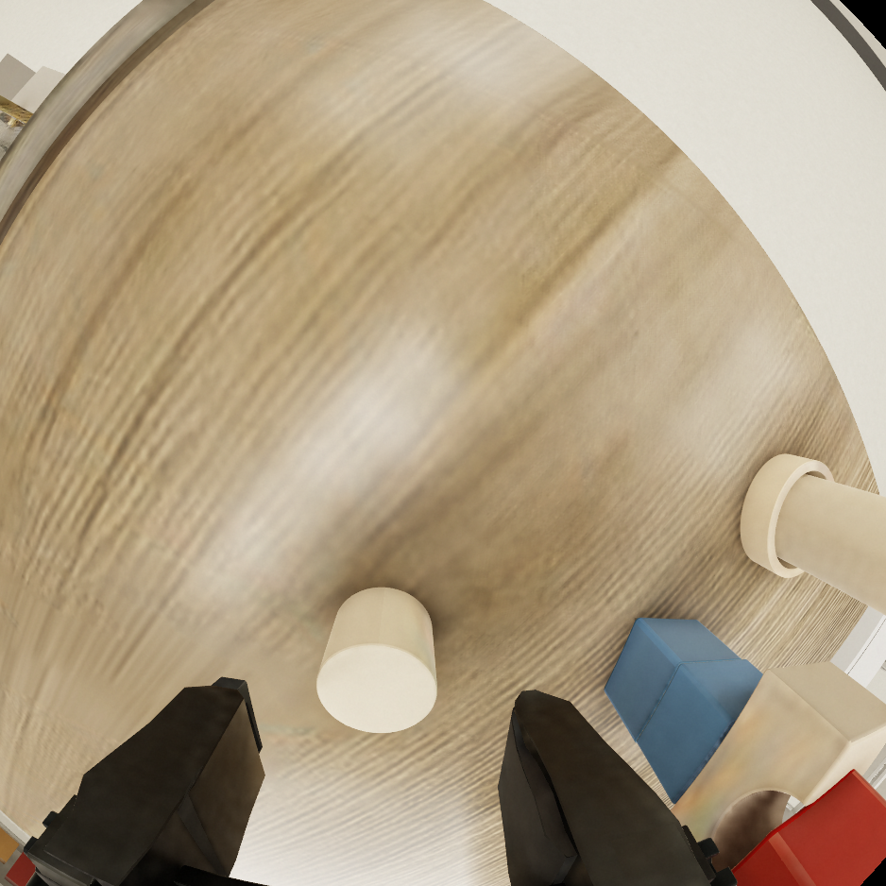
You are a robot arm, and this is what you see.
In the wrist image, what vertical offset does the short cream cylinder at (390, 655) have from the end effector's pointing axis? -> 0.8 cm up
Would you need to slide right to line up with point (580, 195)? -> yes
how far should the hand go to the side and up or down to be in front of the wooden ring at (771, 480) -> 12.1 cm to the right, 4.1 cm up
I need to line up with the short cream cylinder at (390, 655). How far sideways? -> 0.2 cm to the right
